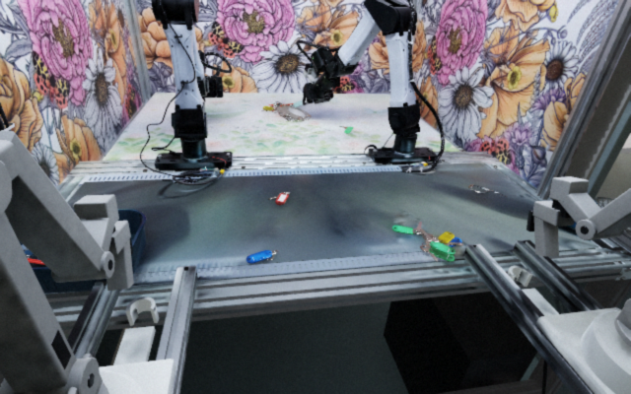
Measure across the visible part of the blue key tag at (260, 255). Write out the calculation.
Actual size ≈ 5.5 cm
Edge pixels: (246, 259), (275, 253)
Size in pixels = √((275 - 246)² + (259 - 253)²) = 30 px
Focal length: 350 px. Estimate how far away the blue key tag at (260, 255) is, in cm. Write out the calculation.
Distance = focal length · actual size / size in pixels = 350 · 5.5 / 30 = 64.2 cm
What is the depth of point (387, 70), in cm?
172.9
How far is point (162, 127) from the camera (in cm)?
120.7
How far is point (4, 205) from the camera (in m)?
0.21
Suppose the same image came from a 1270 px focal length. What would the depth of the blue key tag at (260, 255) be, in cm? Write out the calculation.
Distance = focal length · actual size / size in pixels = 1270 · 5.5 / 30 = 232.8 cm
